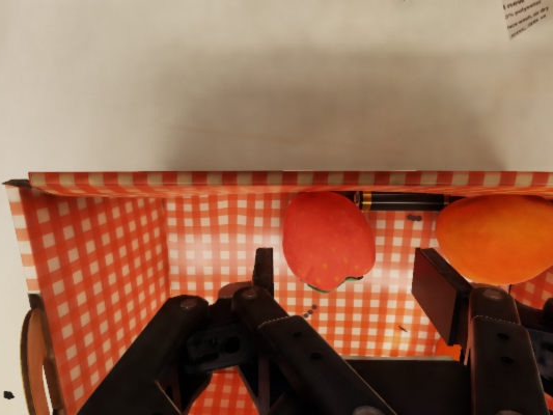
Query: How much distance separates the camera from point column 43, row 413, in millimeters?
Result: 136
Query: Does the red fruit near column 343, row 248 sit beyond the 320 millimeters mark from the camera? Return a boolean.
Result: False
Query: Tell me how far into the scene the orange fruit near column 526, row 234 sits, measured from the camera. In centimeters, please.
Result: 18.2
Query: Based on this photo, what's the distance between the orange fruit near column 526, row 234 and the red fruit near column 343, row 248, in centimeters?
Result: 8.0
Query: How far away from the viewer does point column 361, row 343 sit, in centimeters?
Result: 26.0
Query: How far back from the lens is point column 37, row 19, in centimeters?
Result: 21.2
